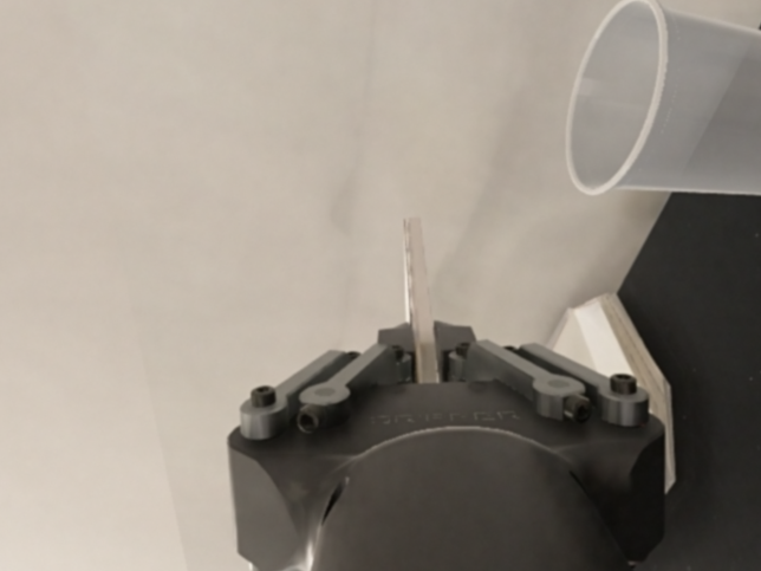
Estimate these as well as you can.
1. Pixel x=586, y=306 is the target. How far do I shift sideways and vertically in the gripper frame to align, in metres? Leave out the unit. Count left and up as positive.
[-0.135, -0.035]
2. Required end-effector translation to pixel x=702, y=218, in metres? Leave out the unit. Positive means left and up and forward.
[-0.179, 0.039, 0.104]
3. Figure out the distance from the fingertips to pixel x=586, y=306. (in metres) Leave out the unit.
0.225
